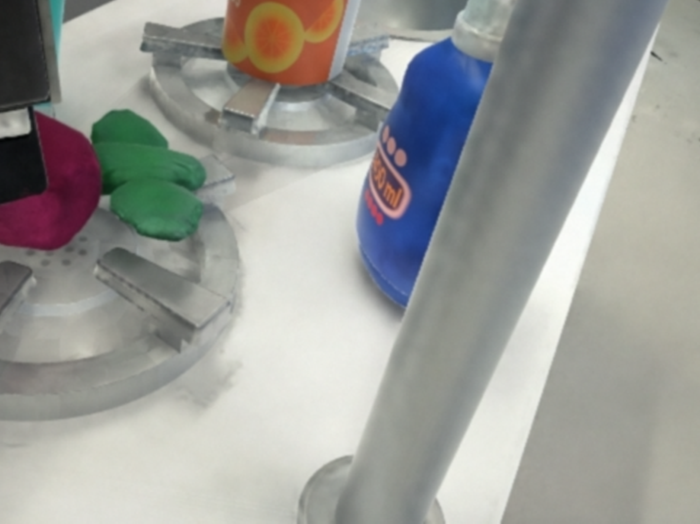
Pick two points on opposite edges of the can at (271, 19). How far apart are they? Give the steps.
Actual size ≈ 6.1 cm
Endpoints: (227, 8), (350, 39)
Apparent size = √((350 − 227)² + (39 − 8)²) = 127 px
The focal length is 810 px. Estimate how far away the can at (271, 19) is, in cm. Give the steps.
Depth = focal length × actual size ÷ apparent size = 810 × 6.1 ÷ 127 = 38.9 cm
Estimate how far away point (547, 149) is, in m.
0.150
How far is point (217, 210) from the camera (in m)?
0.325
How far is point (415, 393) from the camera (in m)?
0.192
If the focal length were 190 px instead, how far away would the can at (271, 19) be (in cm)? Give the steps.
Depth = focal length × actual size ÷ apparent size = 190 × 6.1 ÷ 127 = 9.1 cm
